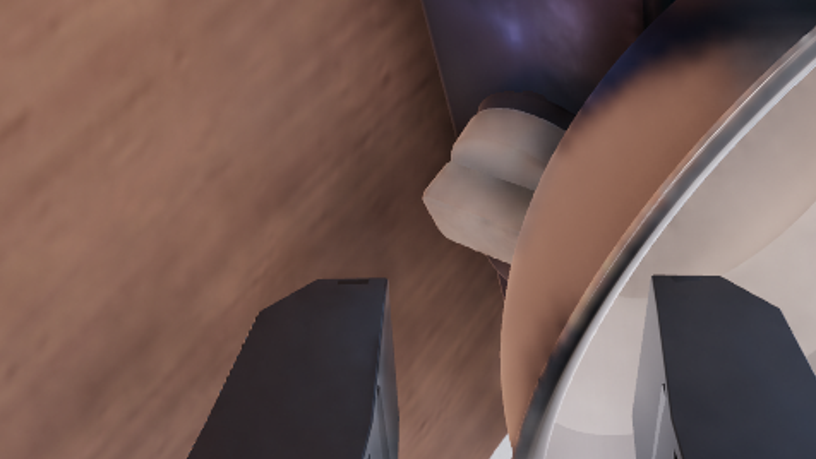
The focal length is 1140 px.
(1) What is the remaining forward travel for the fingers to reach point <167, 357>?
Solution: approximately 1.4 cm
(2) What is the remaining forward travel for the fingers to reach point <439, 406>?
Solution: approximately 5.1 cm
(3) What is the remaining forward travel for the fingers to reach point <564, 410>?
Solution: approximately 1.2 cm
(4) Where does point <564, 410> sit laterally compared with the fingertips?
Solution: right 0.6 cm
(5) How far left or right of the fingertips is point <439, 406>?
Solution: left 1.2 cm
